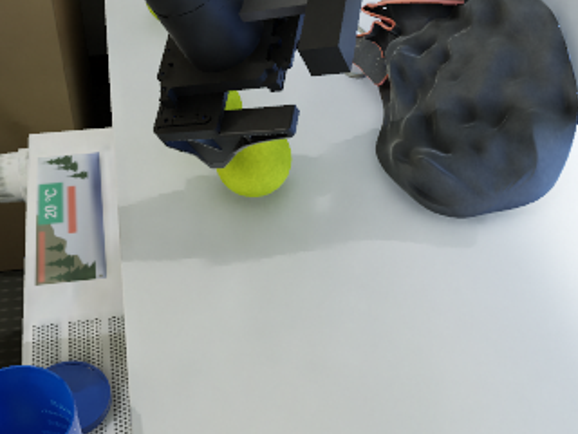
The point at 456,152 is at a depth of 698 mm.
Of the point at 2,24 and the point at 58,160, the one sitting further away is the point at 2,24.
As the crow flies, the point at 58,160 to the point at 456,152 is 504 mm.
The point at 479,123 appears at a camera distance of 719 mm.
The nearer to the camera, of the point at 37,35 and the point at 450,6, is the point at 450,6.
From where the picture was taken, the point at 530,42 is about 750 mm away.
